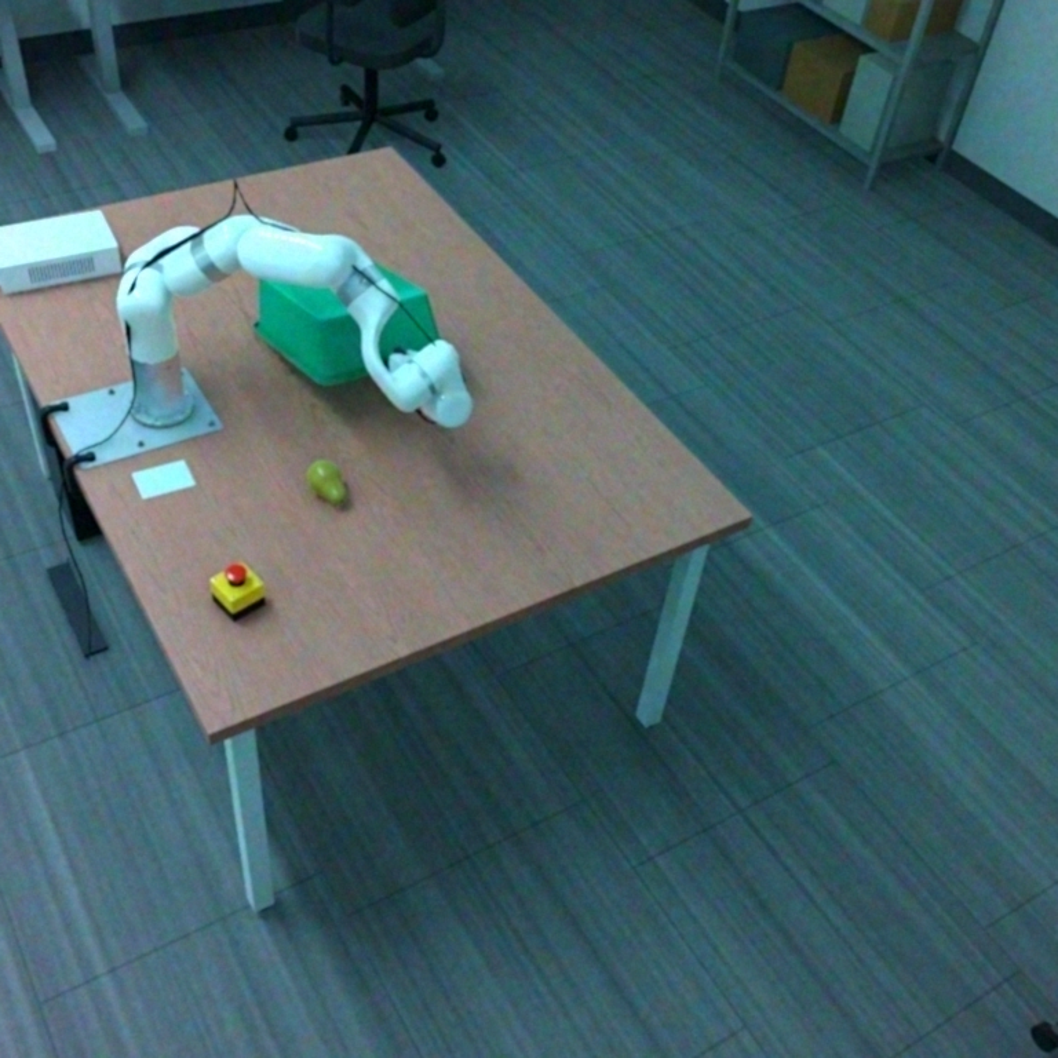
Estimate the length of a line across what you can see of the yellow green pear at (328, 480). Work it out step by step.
Real span ~ 8.4 cm
Edge pixels: (308, 468), (345, 491)
Span in the image = sqrt((345 - 308)**2 + (491 - 468)**2) = 44 px
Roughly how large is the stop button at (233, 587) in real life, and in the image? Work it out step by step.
Real span ~ 8.8 cm
Edge pixels: (221, 573), (254, 610)
Span in the image = sqrt((254 - 221)**2 + (610 - 573)**2) = 50 px
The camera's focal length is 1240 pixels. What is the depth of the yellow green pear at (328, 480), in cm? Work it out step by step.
Distance from the camera = focal length * real span / span in the image = 1240 * 8.4 / 44 = 236.7 cm
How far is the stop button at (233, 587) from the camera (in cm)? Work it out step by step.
Distance from the camera = focal length * real span / span in the image = 1240 * 8.8 / 50 = 218.2 cm
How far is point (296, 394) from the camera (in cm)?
261.7
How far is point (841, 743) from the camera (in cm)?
302.1
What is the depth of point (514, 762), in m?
2.90
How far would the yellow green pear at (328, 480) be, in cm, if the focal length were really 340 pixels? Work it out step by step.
Distance from the camera = focal length * real span / span in the image = 340 * 8.4 / 44 = 64.9 cm
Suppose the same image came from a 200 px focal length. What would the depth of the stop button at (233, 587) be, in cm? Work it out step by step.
Distance from the camera = focal length * real span / span in the image = 200 * 8.8 / 50 = 35.2 cm
